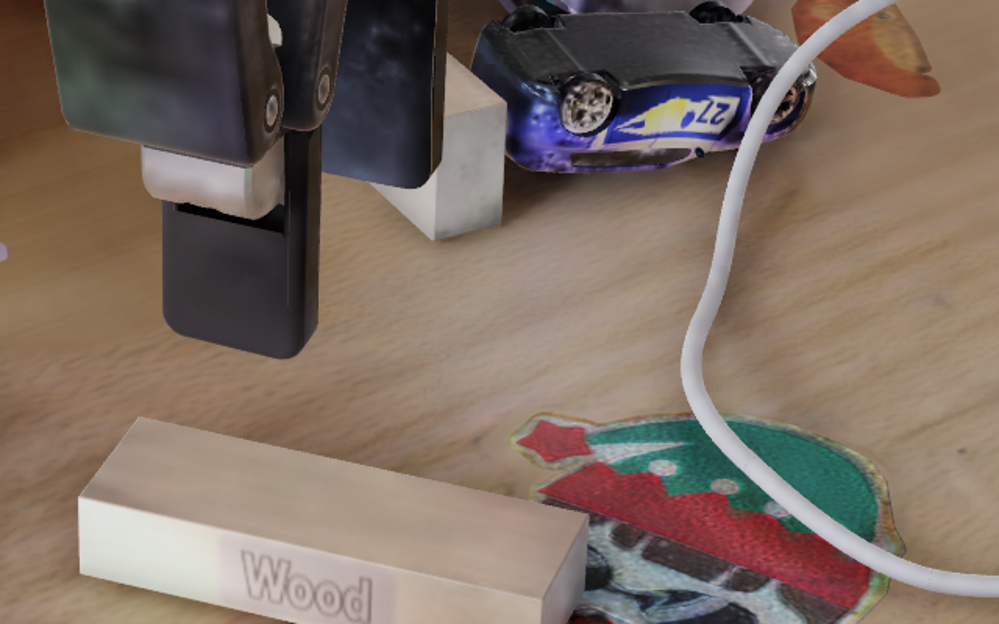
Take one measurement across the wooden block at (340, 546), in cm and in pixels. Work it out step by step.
Actual size ≈ 7.9 cm
Edge pixels: (82, 490), (580, 598)
Size in the image = √((580 - 82)² + (598 - 490)²) = 510 px
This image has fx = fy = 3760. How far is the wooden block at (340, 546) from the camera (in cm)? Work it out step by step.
Distance from the camera = focal length · actual size / size in the image = 3760 · 7.9 / 510 = 58.2 cm
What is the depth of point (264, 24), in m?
0.481
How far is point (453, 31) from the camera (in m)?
0.754
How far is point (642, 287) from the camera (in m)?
0.672
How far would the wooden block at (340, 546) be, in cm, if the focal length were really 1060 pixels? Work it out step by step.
Distance from the camera = focal length · actual size / size in the image = 1060 · 7.9 / 510 = 16.4 cm
